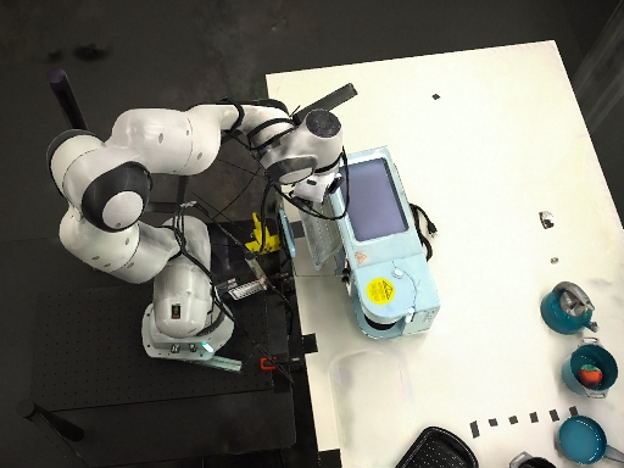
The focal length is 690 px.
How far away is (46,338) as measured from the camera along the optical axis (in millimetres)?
1731

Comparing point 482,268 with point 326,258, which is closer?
point 326,258

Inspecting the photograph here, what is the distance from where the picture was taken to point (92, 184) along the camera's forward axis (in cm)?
106.8

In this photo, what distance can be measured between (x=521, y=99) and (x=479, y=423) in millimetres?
974

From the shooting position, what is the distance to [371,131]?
6.667 ft

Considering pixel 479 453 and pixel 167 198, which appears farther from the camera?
pixel 167 198

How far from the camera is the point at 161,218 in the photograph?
2.77m

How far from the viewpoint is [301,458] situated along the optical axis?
2380 millimetres

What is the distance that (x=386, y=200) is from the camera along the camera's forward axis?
1.73 meters

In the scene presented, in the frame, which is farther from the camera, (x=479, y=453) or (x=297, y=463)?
(x=297, y=463)

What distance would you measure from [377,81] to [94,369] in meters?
1.16

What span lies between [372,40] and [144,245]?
85.81 inches

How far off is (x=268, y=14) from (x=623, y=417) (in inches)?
91.45

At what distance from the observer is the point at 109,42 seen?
10.332 ft

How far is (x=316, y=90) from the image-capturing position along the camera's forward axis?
209.4 centimetres

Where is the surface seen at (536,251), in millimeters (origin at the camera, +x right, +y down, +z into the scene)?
(605, 48, 1866)

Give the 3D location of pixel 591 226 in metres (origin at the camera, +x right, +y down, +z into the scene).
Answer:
(0.765, -0.022, 1.897)
